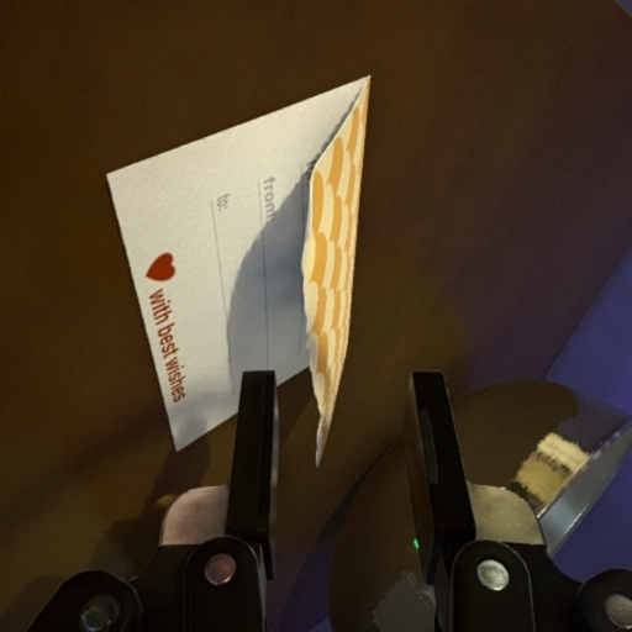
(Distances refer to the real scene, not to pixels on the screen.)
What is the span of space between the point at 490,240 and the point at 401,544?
124 millimetres

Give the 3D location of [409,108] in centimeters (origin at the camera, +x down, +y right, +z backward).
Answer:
(-5.5, 2.5, -16.3)

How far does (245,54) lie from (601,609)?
114 mm

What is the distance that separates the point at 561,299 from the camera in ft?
1.16

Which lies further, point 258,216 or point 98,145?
point 258,216

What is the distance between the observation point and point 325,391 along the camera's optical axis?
0.15 metres

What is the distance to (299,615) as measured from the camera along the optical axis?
1.159 feet

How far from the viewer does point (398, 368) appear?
253 millimetres

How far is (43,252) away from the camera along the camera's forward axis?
0.374 feet

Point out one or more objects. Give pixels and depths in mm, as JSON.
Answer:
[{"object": "greeting card", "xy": [236, 290], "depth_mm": 153}]

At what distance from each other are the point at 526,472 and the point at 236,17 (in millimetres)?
188

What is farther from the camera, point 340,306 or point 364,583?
point 364,583

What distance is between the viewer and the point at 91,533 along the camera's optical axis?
17.3 cm

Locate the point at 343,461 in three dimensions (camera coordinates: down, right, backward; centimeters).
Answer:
(6.4, 1.2, -26.9)

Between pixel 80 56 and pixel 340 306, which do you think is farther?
pixel 340 306

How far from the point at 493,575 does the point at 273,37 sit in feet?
0.35

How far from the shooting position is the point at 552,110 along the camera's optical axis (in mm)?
218

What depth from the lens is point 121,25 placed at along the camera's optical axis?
10.0 cm
